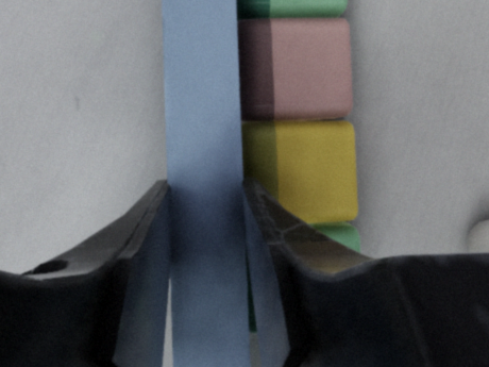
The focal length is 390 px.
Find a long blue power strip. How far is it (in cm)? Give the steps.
Position in the image: (214, 362)
Edges: (165, 150), (242, 148)
Size in pixels = √((242 - 165)² + (150 - 148)²) = 77 px
Physical size ≈ 2.7 cm
Depth = focal length × physical size / size in pixels = 390 × 2.7 / 77 = 13.7 cm
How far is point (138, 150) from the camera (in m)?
0.183
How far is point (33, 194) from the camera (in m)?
0.182
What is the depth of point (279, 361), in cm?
7.6
